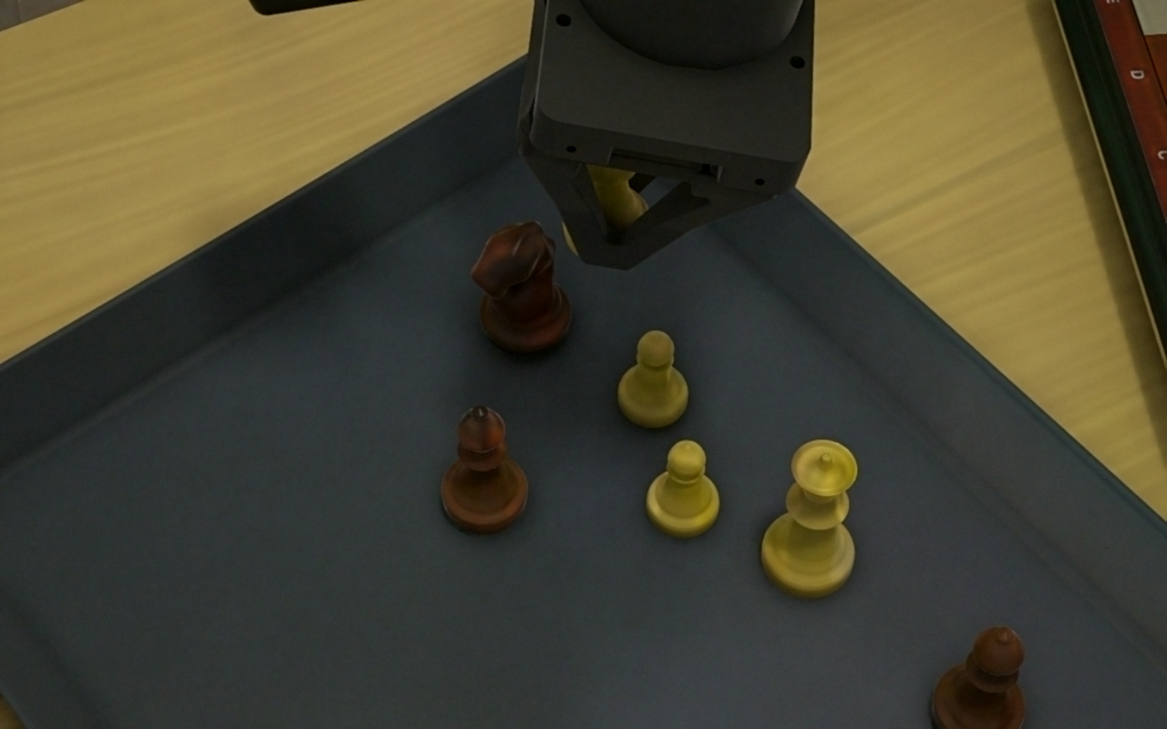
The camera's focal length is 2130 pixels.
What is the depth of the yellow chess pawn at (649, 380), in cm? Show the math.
True span ≈ 2.0 cm
Endpoints: (618, 391), (679, 371)
Span in pixels = √((679 − 618)² + (391 − 371)²) = 64 px
Distance = focal length × true span / span in pixels = 2130 × 2.0 / 64 = 66.6 cm
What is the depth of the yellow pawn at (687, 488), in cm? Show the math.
True span ≈ 2.0 cm
Endpoints: (646, 502), (711, 481)
Span in pixels = √((711 − 646)² + (502 − 481)²) = 68 px
Distance = focal length × true span / span in pixels = 2130 × 2.0 / 68 = 62.6 cm
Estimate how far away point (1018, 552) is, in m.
0.626
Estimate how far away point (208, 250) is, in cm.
65.3
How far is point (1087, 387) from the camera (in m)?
0.663
